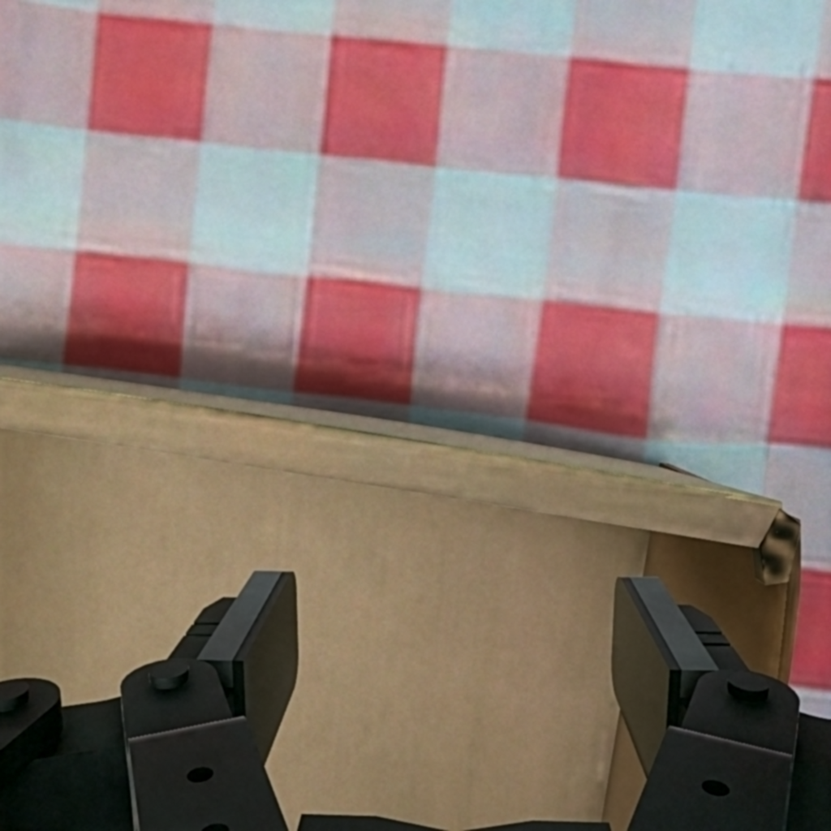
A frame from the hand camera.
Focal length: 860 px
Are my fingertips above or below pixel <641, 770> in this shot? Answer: above
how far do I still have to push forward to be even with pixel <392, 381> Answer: 0.150 metres
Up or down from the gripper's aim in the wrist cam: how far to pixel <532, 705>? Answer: down by 0.088 metres
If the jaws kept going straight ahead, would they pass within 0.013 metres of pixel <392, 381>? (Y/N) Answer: N
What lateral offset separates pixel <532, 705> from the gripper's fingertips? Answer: right by 0.028 metres
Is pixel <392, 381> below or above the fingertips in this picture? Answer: above
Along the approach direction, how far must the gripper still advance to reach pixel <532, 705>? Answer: 0.131 metres
